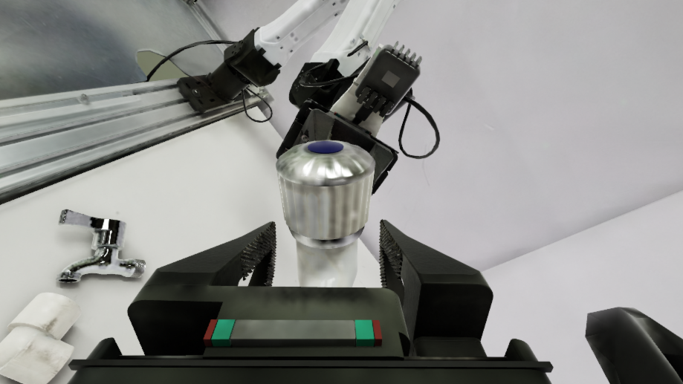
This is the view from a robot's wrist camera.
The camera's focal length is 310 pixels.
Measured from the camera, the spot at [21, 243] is 29.3 cm away.
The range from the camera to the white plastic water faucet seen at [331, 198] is 11.2 cm.
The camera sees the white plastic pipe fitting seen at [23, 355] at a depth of 23.6 cm.
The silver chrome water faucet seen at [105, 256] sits 32.6 cm from the camera.
